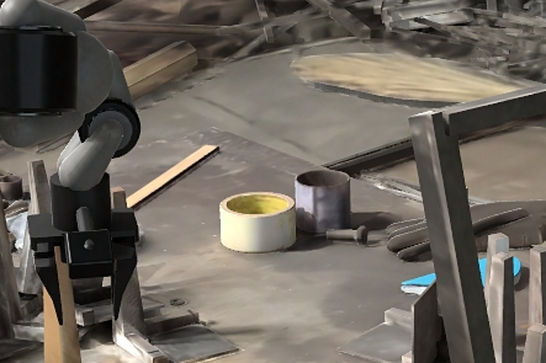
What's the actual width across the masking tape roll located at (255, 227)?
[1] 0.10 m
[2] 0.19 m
[1] 0.10 m
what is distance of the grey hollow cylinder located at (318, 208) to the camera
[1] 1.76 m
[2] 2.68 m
[2] 2.68 m
